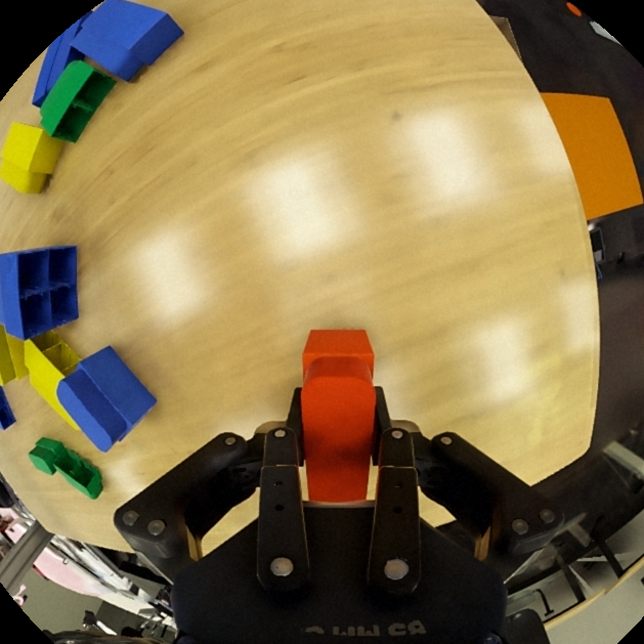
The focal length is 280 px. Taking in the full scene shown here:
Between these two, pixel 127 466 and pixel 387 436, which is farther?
pixel 127 466

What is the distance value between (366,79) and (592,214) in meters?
1.348

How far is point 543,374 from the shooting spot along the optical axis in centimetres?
17.3

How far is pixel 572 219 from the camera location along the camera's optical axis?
14.1 centimetres

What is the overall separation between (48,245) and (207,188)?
0.597 ft

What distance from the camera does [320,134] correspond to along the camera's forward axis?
0.476 ft

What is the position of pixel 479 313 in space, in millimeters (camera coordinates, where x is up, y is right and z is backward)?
(7, 102, -166)

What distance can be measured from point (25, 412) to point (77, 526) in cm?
29.9

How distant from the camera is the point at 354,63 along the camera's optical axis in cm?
13.0

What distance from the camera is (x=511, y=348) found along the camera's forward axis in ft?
0.557

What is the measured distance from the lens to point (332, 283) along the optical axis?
16.8 cm

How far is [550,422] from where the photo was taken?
0.600 feet

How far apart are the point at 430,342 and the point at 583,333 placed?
142 millimetres

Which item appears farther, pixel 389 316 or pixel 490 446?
pixel 490 446

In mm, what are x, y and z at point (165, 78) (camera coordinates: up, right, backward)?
(183, -118, -135)

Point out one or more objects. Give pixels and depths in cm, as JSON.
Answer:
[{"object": "red block", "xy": [334, 441], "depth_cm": 10.8}, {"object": "large blue block", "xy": [23, 294], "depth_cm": 12.4}]

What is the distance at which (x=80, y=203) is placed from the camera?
16.1cm

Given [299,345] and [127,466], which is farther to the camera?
[127,466]
